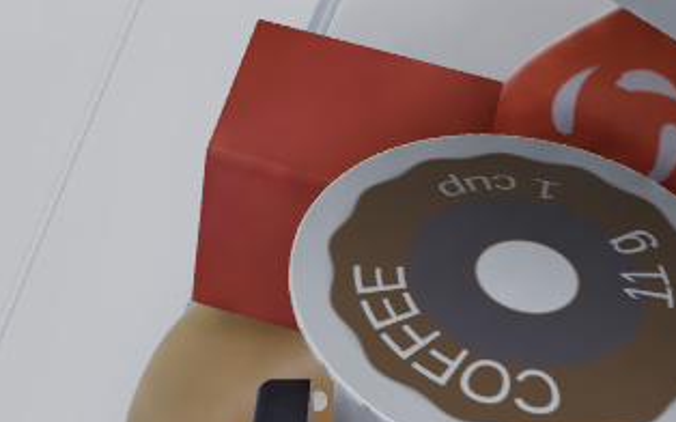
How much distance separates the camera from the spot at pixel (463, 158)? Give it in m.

0.144

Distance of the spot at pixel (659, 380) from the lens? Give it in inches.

4.7

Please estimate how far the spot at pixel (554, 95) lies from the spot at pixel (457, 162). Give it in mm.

28

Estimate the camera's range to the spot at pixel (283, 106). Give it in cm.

17.4

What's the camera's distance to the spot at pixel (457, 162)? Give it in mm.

143

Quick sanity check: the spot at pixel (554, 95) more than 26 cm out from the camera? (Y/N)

N

